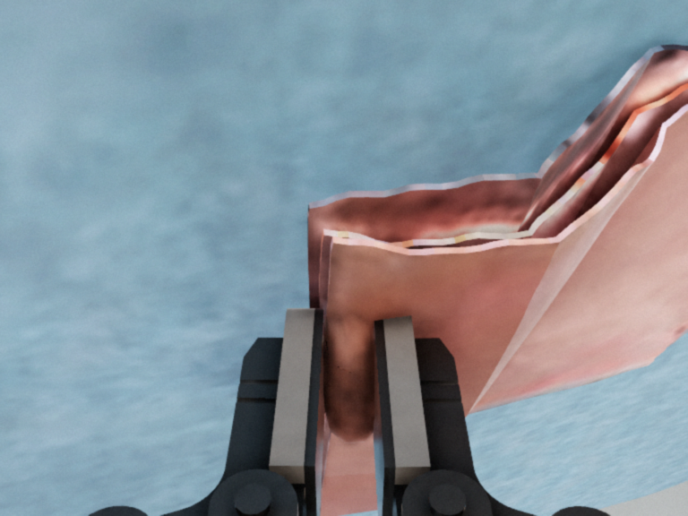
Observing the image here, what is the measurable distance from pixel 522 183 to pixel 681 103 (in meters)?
0.048

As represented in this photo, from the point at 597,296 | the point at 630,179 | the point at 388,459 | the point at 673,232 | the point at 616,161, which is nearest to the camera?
the point at 388,459

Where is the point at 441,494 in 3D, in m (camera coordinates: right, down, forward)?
(0.013, 0.032, 0.108)

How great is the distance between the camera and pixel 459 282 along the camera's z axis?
134 millimetres

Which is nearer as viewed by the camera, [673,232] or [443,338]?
[443,338]

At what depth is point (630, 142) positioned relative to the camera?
0.530 feet

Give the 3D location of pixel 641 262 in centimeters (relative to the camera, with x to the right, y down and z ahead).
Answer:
(7.8, 0.1, 21.0)

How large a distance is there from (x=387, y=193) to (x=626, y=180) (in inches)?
1.88

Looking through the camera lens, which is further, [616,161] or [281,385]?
[616,161]

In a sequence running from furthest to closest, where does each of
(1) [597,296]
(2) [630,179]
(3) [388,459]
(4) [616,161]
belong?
(1) [597,296] > (4) [616,161] > (2) [630,179] > (3) [388,459]

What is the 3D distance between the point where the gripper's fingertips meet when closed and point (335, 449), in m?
0.066

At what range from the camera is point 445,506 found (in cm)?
10.6

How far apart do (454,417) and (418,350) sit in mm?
16

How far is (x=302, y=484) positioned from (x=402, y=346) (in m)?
0.030

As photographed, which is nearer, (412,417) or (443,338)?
(412,417)

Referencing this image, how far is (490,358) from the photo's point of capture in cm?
16.2

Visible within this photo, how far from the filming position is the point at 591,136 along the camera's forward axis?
14.7cm

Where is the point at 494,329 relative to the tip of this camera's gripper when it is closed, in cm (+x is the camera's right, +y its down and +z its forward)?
(2.8, -0.7, 0.7)

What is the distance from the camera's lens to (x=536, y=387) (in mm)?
283

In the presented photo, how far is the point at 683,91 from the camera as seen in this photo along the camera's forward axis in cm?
15.1

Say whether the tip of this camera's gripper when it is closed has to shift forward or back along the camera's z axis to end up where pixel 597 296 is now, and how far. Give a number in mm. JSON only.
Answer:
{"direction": "forward", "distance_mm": 76}

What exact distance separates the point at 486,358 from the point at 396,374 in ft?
0.127

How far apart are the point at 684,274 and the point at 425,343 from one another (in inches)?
4.72

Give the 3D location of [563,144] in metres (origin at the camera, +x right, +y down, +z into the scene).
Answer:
(0.037, -0.019, 0.134)

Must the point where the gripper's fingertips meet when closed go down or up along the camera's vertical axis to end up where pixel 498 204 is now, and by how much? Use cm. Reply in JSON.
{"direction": "up", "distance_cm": 2.9}

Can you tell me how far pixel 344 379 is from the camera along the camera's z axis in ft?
0.449

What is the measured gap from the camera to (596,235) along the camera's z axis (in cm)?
16.1
